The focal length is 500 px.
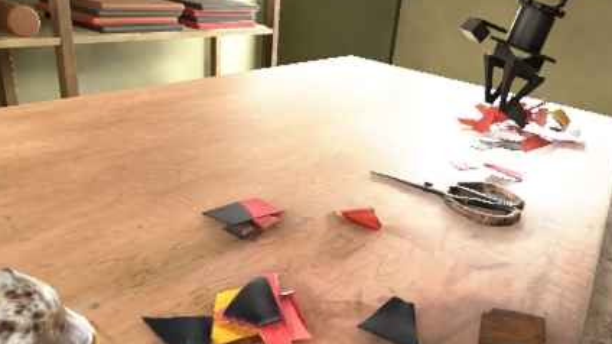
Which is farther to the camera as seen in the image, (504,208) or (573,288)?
(504,208)

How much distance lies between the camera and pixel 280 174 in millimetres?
737

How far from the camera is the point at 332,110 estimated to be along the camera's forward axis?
1083 mm

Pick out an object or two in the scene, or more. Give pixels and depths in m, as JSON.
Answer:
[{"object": "scissors", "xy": [504, 220], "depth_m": 0.628}]

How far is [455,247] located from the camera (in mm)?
574

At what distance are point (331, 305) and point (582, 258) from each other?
33.9 centimetres

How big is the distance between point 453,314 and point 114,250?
0.338 m

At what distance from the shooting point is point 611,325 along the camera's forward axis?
0.478 meters

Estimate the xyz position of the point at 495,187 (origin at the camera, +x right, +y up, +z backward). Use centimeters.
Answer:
(28.9, -2.3, -72.6)

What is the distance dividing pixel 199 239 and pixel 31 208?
0.188m

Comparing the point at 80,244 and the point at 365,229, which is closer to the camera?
the point at 80,244

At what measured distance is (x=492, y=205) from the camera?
2.227 feet

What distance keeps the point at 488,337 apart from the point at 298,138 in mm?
546

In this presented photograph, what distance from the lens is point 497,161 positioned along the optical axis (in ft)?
2.890

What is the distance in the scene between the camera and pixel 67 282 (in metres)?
0.469

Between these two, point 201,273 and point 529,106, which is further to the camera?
point 529,106

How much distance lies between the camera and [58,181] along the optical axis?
65.6 centimetres

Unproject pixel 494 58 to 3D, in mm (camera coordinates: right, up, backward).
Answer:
(306, 183, -785)
